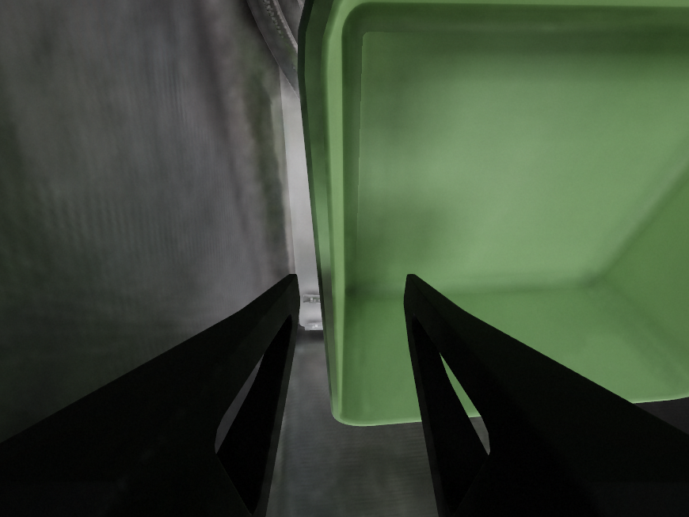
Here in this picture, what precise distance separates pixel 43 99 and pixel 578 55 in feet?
0.715

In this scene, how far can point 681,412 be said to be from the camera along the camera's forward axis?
0.321 m

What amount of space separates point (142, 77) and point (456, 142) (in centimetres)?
15.8

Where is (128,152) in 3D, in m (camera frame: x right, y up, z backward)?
(-0.064, 0.032, -0.083)

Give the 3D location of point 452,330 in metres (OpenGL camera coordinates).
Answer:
(0.023, -0.015, -0.059)

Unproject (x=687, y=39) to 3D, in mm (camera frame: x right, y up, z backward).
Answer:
(182, 116, -136)

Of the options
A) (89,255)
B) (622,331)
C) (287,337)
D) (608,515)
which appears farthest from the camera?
(622,331)

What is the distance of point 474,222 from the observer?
21.3cm

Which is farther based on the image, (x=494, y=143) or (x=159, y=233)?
(x=494, y=143)

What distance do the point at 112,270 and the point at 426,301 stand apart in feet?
0.285

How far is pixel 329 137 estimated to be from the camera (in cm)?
6.2

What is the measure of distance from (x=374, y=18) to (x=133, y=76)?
0.106m

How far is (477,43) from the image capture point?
0.134 m

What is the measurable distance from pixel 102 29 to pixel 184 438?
0.324 feet

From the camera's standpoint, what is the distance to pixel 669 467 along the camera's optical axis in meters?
0.029

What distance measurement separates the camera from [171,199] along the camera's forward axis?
0.350 feet

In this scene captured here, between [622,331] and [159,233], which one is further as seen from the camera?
[622,331]

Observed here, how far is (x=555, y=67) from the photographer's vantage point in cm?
14.3

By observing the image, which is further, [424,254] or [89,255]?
[424,254]

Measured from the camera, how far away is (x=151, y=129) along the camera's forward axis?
9.3cm

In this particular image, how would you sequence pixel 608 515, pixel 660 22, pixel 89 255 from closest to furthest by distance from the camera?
1. pixel 608 515
2. pixel 89 255
3. pixel 660 22

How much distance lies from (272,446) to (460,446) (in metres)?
0.050

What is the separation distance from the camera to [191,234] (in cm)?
12.3
